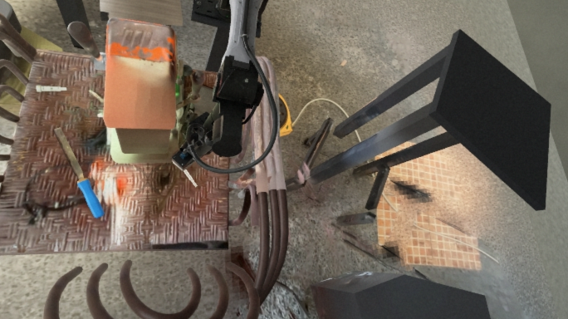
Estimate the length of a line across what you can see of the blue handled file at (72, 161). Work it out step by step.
Physical size ≈ 24.0 cm
Opposite edges: (56, 128), (100, 216)
Size in pixels = √((100 − 56)² + (216 − 128)²) = 98 px
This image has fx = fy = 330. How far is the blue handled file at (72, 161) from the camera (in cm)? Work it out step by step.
Depth = focal length × physical size / size in pixels = 330 × 24.0 / 98 = 80.8 cm
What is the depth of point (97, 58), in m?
0.654
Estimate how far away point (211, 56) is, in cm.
126.4
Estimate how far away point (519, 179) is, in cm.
68.1
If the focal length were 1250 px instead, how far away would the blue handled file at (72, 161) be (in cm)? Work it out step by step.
Depth = focal length × physical size / size in pixels = 1250 × 24.0 / 98 = 306.1 cm
